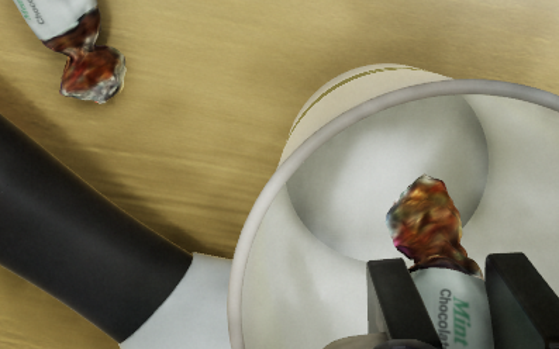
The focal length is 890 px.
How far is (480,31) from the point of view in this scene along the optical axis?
26.3 cm

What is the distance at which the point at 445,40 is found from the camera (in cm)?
26.3

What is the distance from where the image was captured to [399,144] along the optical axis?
26.4 cm

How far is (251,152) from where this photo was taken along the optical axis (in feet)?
0.889

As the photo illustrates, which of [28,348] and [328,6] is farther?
[28,348]

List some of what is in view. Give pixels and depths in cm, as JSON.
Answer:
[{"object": "white brush", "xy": [2, 221], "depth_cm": 23.6}]

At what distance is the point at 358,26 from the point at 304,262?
70mm

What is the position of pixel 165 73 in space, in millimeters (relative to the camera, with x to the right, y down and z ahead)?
(-34, -30, 263)

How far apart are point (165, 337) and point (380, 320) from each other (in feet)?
0.397

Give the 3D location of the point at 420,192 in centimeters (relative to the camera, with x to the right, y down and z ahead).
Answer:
(2.8, 0.4, 18.1)

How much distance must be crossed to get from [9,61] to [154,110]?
0.044 metres

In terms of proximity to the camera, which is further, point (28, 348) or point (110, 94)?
point (28, 348)

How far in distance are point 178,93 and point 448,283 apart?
0.123 metres

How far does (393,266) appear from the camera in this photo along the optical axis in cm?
16.4

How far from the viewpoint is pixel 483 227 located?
0.262 m

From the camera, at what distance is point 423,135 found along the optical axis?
0.264m

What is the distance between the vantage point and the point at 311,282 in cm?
24.3
